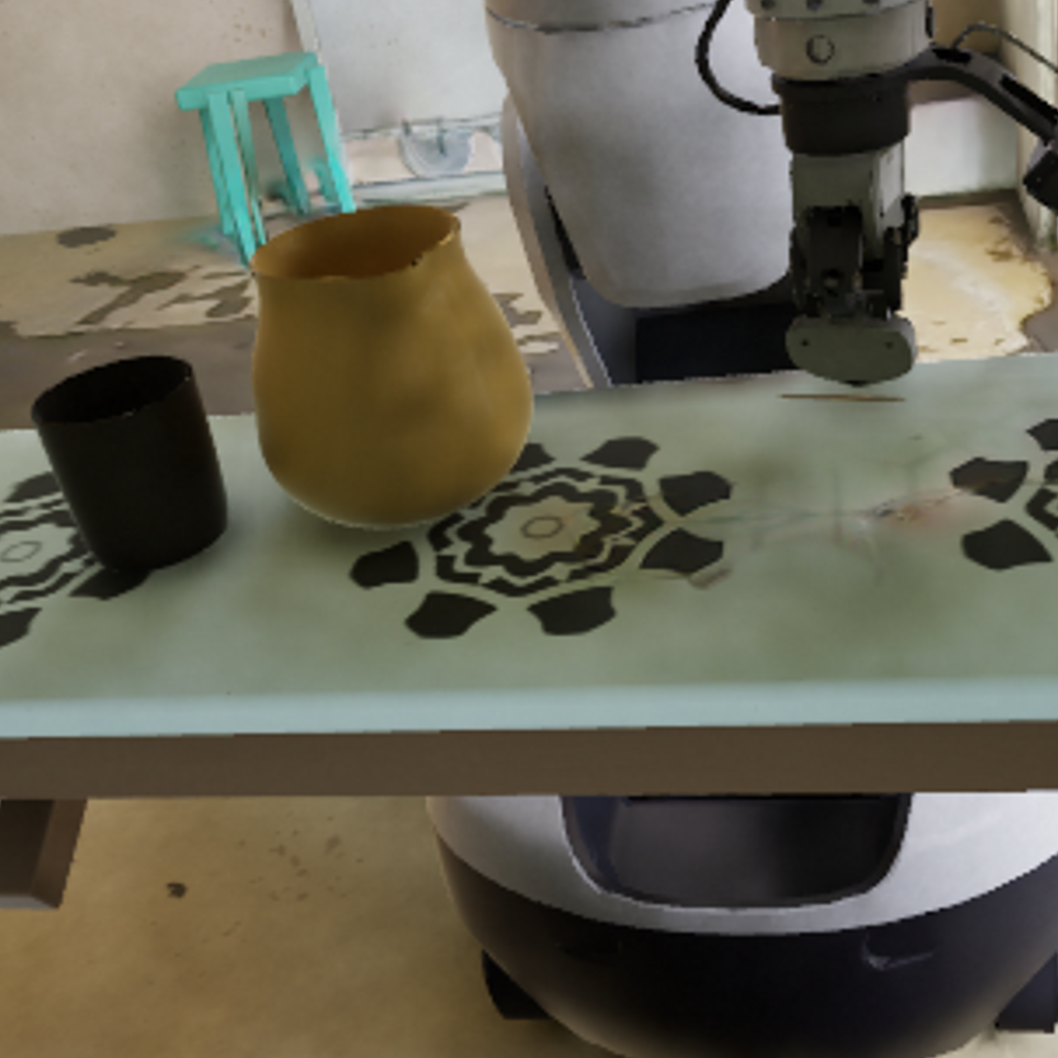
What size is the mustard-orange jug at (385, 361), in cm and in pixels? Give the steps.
Real size: about 15.7 cm
Endpoints: (360, 209), (413, 526)
Apparent size = sqrt((413 - 360)^2 + (526 - 209)^2) = 321 px
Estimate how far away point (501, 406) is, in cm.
61.1
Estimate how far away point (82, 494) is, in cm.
60.4
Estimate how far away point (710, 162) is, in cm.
83.4
